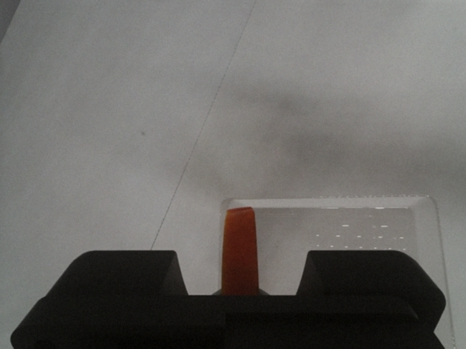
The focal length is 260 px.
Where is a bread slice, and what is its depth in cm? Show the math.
Position in the image: (237, 258)
Edge pixels: (222, 250), (257, 250)
Size in the image = 257 − 222 = 35 px
Physical size ≈ 1.8 cm
Depth = focal length × physical size / size in the image = 260 × 1.8 / 35 = 13.4 cm
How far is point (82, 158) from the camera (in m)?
0.450
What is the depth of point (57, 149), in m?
0.477
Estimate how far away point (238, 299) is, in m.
0.040
